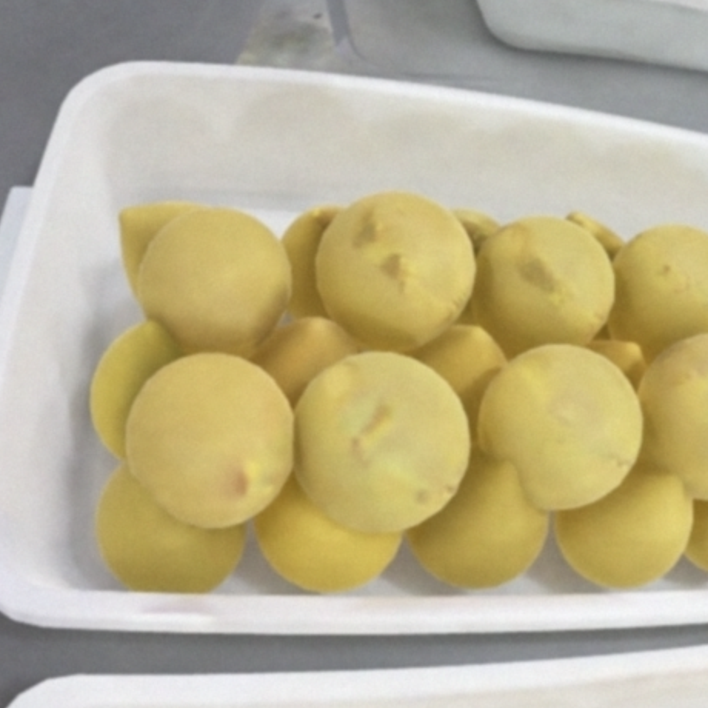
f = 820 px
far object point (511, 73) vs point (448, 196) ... point (511, 73)
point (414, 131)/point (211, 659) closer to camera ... point (211, 659)
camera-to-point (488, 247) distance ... 0.315 meters
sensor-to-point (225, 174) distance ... 0.420 meters
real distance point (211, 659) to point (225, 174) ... 0.240 meters
